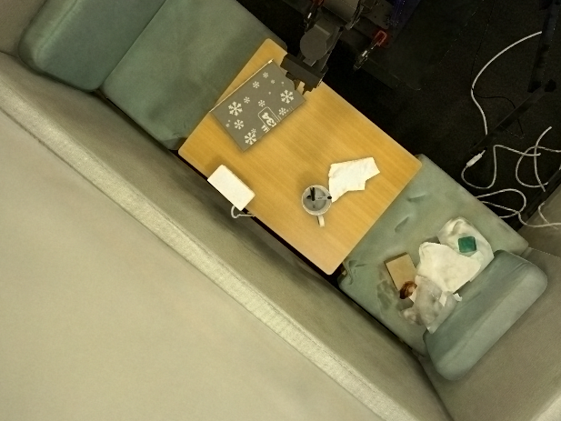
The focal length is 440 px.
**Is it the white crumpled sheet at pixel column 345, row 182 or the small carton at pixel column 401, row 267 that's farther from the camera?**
small carton

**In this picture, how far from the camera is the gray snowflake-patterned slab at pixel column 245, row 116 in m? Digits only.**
1.42

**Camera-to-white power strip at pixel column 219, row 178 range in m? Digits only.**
1.36

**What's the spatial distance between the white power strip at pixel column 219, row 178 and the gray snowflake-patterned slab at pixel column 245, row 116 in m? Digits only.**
0.23

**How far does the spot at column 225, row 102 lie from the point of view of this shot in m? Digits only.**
1.42

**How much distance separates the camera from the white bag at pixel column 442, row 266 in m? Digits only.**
1.65

